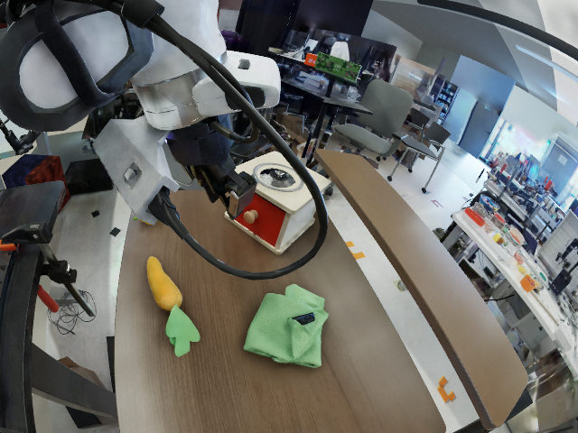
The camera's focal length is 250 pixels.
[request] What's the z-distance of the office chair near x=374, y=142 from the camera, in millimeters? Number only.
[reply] 1867
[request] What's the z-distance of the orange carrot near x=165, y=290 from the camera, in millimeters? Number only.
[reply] 303
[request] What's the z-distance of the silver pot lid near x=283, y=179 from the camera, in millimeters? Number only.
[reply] 448
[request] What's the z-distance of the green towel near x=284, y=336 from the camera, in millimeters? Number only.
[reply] 313
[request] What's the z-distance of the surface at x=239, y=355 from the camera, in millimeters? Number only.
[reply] 298
